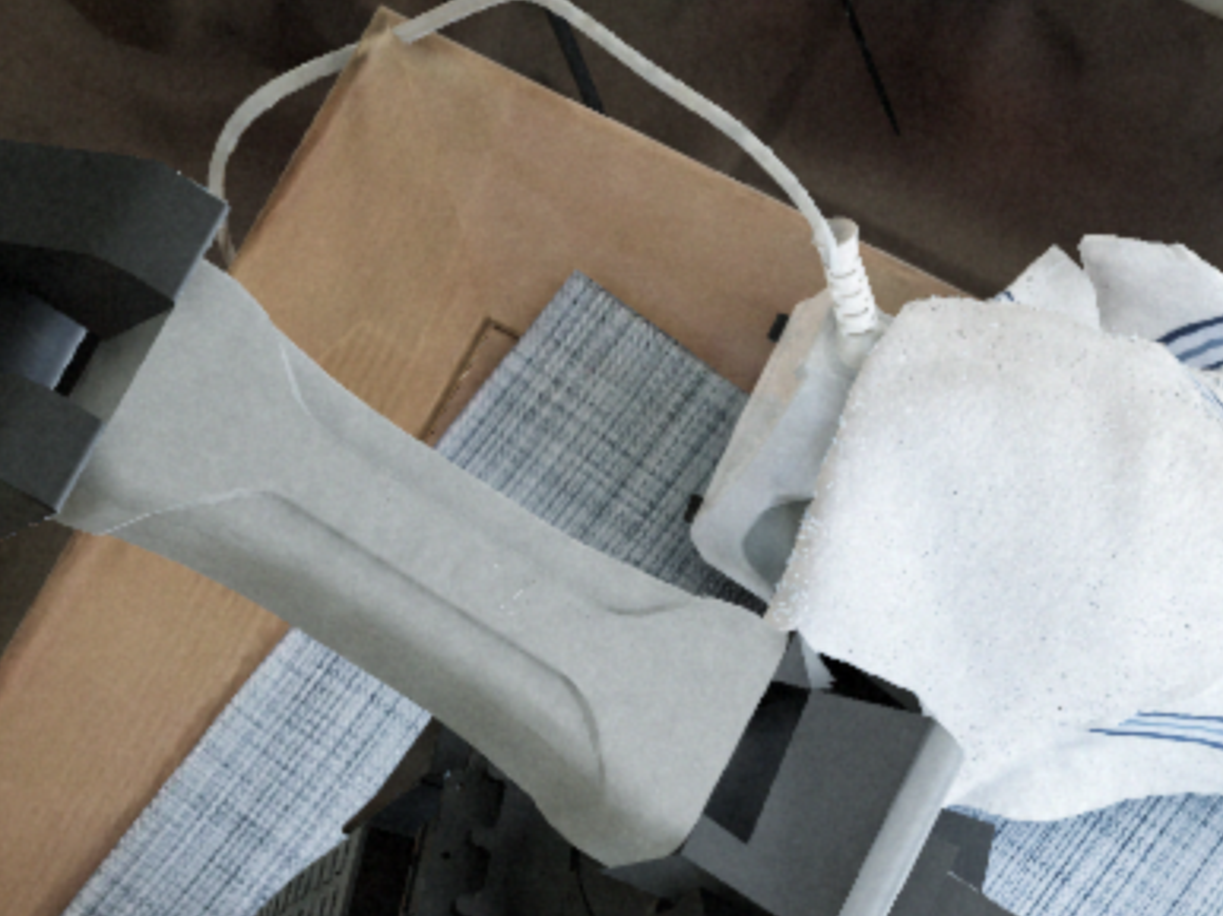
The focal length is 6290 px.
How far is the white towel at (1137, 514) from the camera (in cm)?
203.5
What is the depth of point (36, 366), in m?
1.58
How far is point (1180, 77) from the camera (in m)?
2.75
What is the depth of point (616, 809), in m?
1.56
